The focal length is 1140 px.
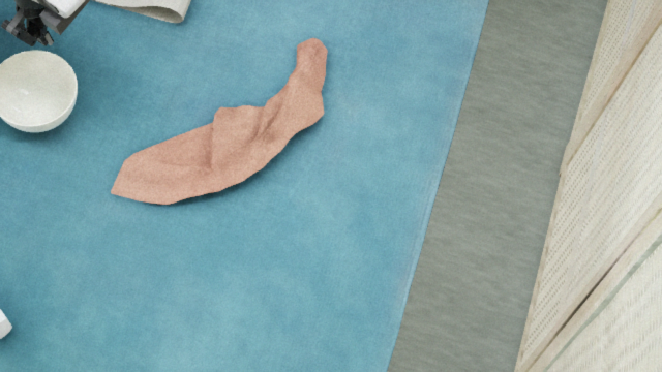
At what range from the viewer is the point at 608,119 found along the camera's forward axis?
6.743 feet

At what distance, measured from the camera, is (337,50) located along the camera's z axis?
1.67 meters

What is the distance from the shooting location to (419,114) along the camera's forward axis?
1.63 metres

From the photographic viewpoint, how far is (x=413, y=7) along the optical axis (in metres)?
1.71

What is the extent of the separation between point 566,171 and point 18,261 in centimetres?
124.5

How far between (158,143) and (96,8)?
0.24 m

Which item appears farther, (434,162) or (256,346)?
(434,162)

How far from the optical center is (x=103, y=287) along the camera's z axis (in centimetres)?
149.7

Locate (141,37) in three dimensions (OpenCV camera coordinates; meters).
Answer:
(-0.274, -0.215, 1.653)

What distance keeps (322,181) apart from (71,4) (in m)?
0.43

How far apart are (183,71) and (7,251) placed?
0.35 m

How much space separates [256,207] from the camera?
155.8cm

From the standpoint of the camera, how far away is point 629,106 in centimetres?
189.1

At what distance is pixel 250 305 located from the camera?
1.50 m

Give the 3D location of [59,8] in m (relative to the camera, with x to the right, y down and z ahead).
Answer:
(-0.315, -0.206, 1.327)

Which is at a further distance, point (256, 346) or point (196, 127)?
point (196, 127)
